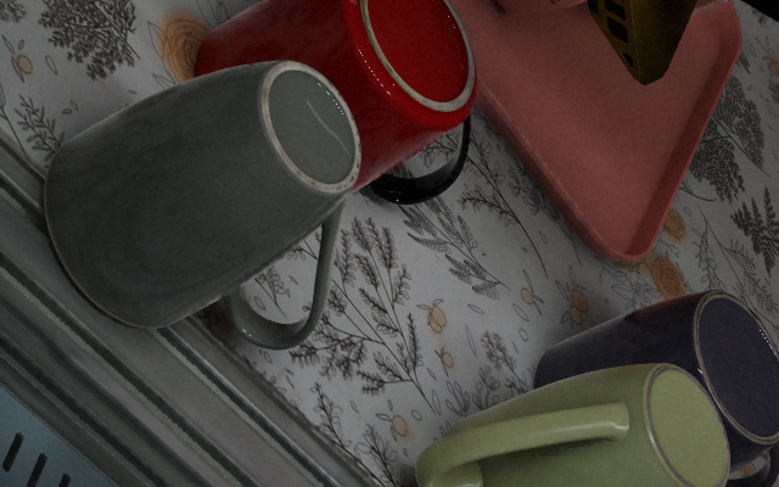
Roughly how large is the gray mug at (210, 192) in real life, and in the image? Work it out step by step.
True span ≈ 11.4 cm
Endpoints: (48, 165), (343, 215)
Apparent span = √((343 - 48)² + (215 - 165)²) = 299 px
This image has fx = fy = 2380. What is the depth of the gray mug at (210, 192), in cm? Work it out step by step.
Distance from the camera = focal length × true span / apparent span = 2380 × 11.4 / 299 = 90.7 cm
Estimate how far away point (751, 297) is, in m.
1.276
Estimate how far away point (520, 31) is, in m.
1.195
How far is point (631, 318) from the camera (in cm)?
107.3
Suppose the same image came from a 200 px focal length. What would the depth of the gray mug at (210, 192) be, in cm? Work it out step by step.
Distance from the camera = focal length × true span / apparent span = 200 × 11.4 / 299 = 7.6 cm
